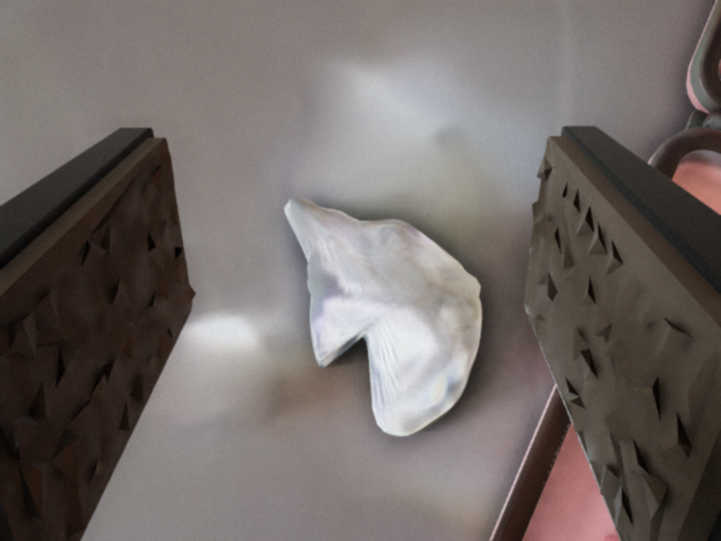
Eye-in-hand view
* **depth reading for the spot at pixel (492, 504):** 12.2 cm
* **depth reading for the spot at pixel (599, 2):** 13.6 cm
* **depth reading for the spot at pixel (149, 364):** 7.0 cm
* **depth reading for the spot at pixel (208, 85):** 13.5 cm
